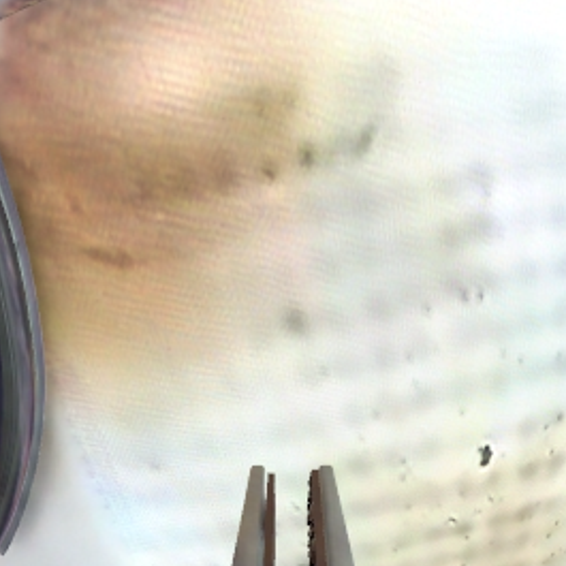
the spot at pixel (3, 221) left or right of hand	left
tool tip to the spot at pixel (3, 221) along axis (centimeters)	7
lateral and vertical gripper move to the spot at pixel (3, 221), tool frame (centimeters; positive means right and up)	-11, 7
